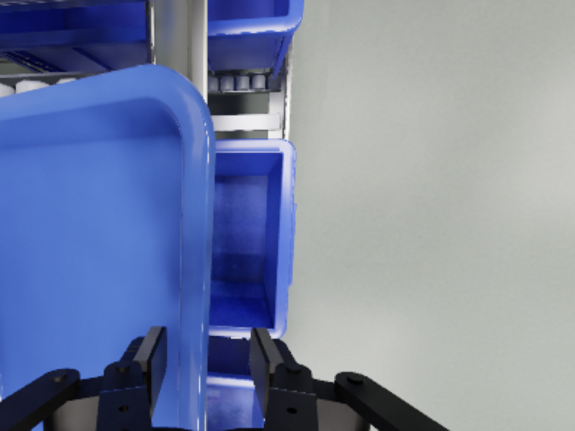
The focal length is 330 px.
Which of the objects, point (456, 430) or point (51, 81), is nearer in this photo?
point (51, 81)

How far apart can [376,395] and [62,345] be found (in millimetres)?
217

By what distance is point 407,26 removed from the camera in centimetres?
91.5

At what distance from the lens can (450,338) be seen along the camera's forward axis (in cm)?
92.7

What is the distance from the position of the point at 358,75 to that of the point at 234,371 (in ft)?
2.48

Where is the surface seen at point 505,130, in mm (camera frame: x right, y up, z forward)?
(449, 166, 905)

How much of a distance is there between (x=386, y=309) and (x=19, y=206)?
0.90 m

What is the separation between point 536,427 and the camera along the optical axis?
0.92 metres

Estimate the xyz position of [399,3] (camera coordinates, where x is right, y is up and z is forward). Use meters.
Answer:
(0.221, 0.461, 0.915)

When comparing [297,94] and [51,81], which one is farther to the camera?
[297,94]

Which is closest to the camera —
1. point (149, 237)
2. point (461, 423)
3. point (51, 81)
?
point (149, 237)

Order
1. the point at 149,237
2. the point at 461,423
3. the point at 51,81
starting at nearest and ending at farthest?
the point at 149,237 < the point at 51,81 < the point at 461,423

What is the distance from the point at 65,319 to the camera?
19.4cm

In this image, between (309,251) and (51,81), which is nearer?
(51,81)

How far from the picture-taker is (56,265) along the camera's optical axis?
194mm

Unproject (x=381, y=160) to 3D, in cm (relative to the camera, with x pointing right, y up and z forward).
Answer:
(20.3, 11.6, 92.8)

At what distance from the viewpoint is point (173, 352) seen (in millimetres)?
166

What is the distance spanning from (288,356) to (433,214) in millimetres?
861

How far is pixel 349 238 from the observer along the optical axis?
940mm

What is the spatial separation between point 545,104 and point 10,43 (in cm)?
104.8

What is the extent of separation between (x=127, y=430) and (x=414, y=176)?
92.7 centimetres

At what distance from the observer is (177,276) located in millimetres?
163

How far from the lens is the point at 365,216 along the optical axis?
0.94 meters
